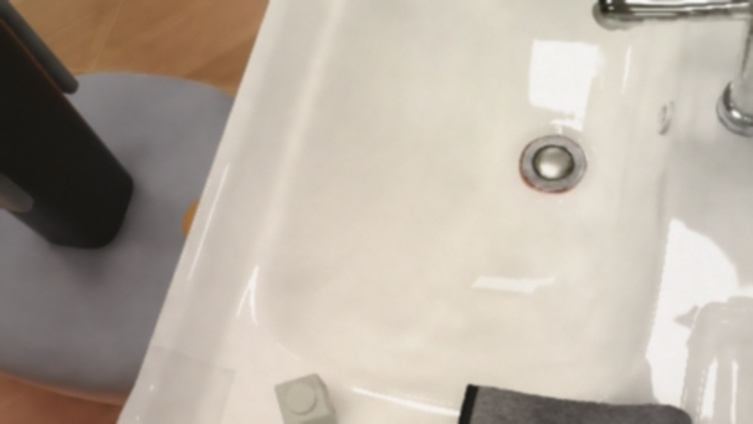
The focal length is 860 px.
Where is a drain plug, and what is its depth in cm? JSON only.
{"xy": [556, 156], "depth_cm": 82.0}
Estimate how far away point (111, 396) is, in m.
1.35
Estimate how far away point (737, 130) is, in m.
0.66
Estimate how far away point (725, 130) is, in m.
0.67
